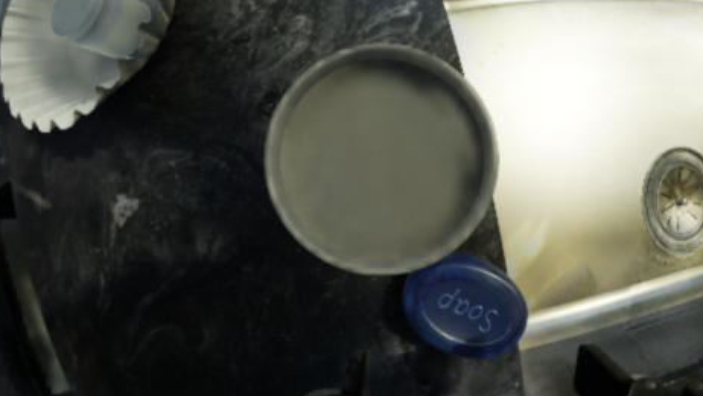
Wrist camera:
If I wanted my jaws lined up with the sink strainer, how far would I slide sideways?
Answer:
Right: 31 cm
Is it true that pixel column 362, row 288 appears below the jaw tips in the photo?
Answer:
No
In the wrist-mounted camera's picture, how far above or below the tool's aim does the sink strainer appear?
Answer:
Up: 7 cm
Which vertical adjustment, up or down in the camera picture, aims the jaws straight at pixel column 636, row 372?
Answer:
Down
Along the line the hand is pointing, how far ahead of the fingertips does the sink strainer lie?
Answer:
23 cm
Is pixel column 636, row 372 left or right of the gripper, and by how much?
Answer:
Right: 17 cm
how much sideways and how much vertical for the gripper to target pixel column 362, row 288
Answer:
Left: 5 cm, up: 0 cm
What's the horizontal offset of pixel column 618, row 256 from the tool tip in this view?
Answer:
Right: 21 cm
